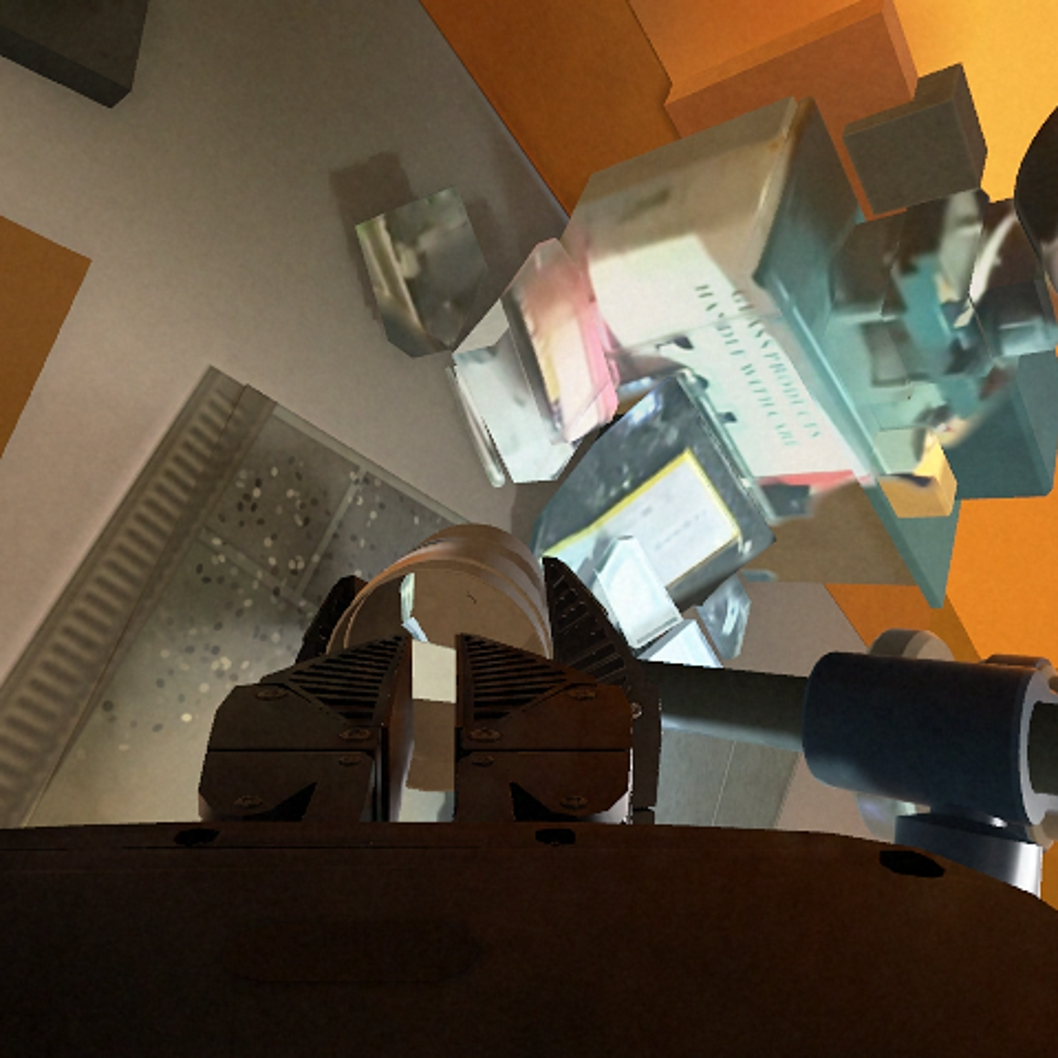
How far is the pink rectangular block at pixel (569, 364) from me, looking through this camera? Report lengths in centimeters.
40 cm.

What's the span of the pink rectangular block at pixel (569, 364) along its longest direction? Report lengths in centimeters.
9 cm.

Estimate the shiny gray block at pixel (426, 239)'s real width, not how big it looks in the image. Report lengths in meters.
0.05 m.

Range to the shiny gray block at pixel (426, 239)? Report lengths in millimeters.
357 mm.

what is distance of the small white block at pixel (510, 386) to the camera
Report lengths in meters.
0.39 m.

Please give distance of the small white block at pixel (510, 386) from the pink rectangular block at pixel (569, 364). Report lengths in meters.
0.03 m.

